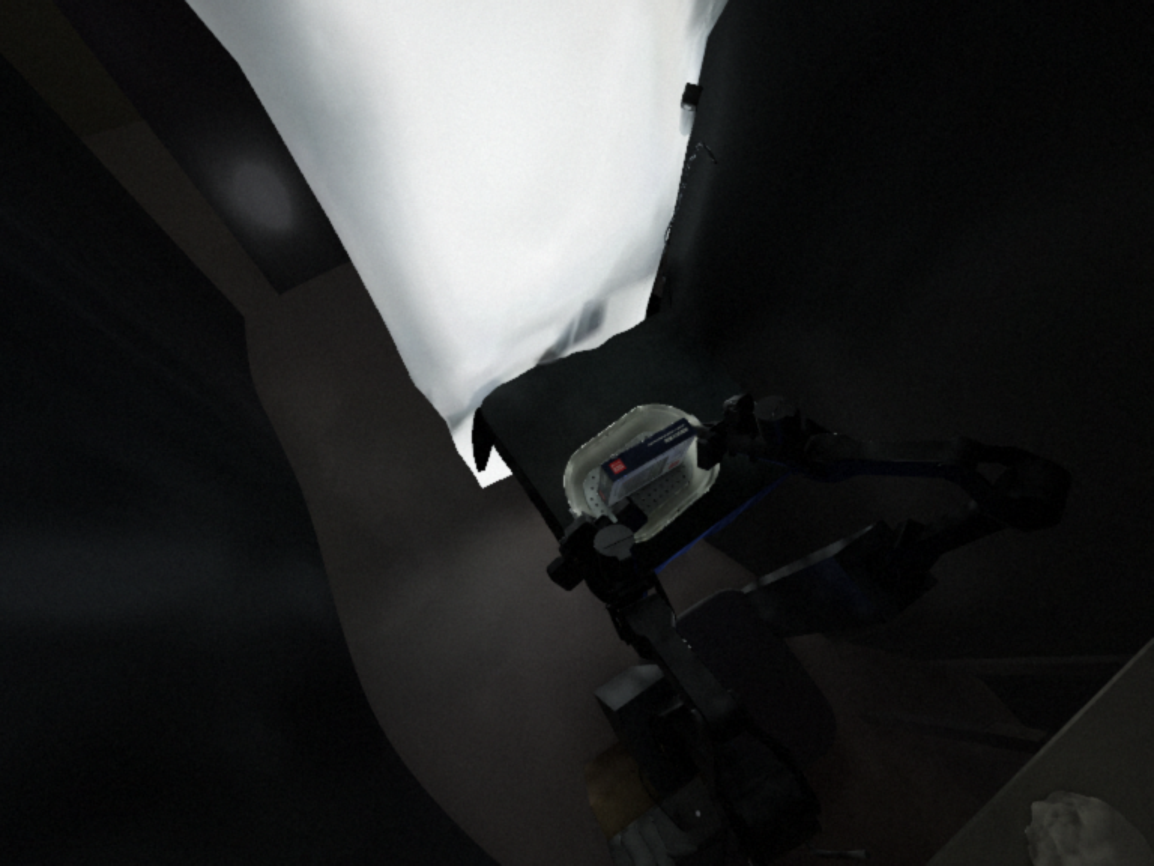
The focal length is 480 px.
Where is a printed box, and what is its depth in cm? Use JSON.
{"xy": [658, 453], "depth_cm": 81.1}
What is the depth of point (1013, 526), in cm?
60.3
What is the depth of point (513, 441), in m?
1.008
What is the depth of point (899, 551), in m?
0.786
